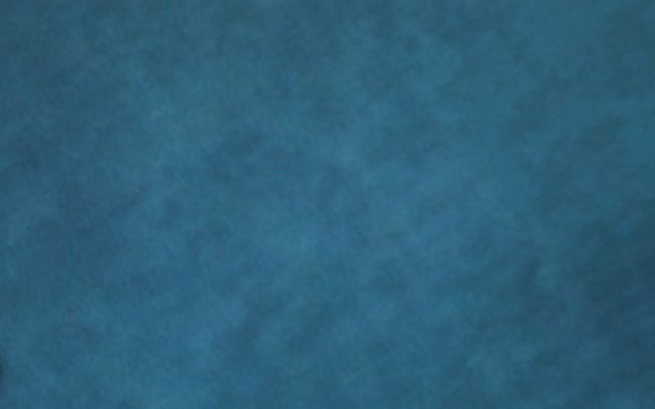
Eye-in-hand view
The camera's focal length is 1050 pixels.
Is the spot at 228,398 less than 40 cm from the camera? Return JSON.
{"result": true}
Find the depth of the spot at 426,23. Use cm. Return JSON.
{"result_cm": 25.0}
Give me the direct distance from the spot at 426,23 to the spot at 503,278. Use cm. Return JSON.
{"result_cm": 6.4}
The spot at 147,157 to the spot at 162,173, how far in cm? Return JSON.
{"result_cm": 0.6}
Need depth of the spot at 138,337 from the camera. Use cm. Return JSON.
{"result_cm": 28.6}
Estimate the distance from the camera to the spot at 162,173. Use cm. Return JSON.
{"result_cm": 27.9}
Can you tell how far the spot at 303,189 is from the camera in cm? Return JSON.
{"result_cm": 26.6}
